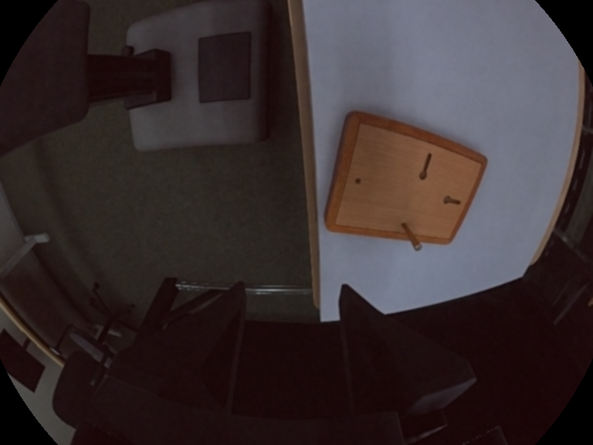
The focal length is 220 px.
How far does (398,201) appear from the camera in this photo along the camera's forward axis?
0.209 metres

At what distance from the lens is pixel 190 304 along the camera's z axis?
105.6 cm

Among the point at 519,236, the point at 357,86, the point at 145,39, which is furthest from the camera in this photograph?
the point at 145,39

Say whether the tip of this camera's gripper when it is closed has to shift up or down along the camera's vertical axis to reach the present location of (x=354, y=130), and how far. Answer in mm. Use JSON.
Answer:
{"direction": "up", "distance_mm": 113}

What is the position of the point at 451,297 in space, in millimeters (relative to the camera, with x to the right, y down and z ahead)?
(289, 139, 334)

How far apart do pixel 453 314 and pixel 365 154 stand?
1.505m

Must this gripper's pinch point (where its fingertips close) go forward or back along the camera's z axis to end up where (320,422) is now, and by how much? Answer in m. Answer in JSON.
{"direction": "back", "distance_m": 0.082}

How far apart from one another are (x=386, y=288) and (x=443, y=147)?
216 mm

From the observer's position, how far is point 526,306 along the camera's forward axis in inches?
31.52

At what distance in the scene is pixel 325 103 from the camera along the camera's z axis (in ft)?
0.588

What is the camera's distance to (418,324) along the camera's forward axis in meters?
1.151

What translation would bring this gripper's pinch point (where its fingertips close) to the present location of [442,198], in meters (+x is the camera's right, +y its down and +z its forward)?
(0.159, -0.063, 0.093)

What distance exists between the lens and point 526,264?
308 millimetres

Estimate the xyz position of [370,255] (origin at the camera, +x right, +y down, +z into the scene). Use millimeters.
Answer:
(93, 41, 272)

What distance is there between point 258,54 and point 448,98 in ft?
1.702

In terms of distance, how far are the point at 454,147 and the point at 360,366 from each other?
0.209 m

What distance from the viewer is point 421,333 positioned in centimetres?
109.1

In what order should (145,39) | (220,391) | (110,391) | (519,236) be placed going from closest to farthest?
(110,391) < (220,391) < (519,236) < (145,39)

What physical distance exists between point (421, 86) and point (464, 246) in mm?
235

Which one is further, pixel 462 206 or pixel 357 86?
pixel 462 206

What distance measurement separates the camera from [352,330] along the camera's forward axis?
0.096 m

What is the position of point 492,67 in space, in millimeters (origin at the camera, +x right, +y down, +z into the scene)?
(219, -173, 139)

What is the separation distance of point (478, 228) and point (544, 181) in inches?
7.00

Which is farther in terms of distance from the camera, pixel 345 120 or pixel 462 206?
pixel 462 206

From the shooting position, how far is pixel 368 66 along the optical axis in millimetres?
159

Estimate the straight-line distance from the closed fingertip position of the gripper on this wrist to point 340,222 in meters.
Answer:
0.123

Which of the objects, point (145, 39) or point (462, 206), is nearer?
point (462, 206)
